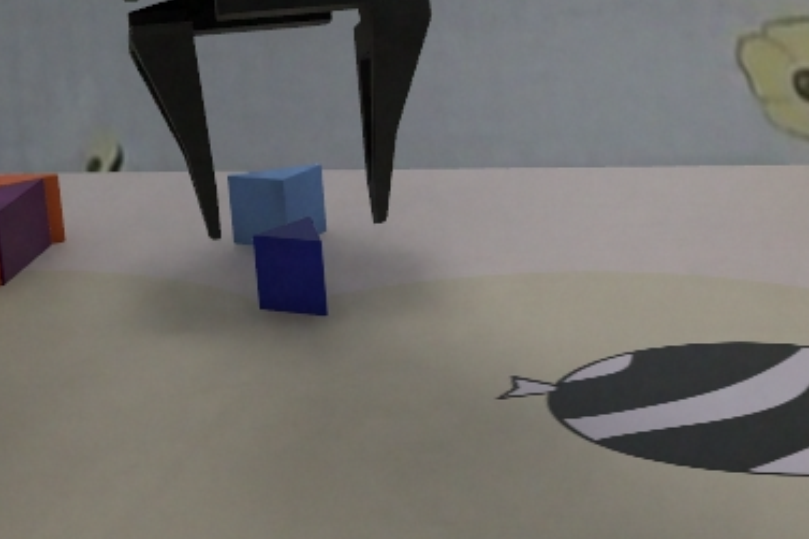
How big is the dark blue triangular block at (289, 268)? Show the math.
True span ≈ 3.3 cm
Edges: (285, 223), (293, 313)
Span in the image = √((293 − 285)² + (313 − 223)²) = 90 px
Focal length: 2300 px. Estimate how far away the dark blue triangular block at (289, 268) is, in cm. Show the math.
Distance from the camera = focal length × true span ÷ span in the image = 2300 × 3.3 ÷ 90 = 84.3 cm
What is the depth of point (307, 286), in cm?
81.0
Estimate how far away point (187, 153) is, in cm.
78.3
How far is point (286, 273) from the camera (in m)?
0.81
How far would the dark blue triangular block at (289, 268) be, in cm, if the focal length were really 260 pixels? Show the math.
Distance from the camera = focal length × true span ÷ span in the image = 260 × 3.3 ÷ 90 = 9.5 cm
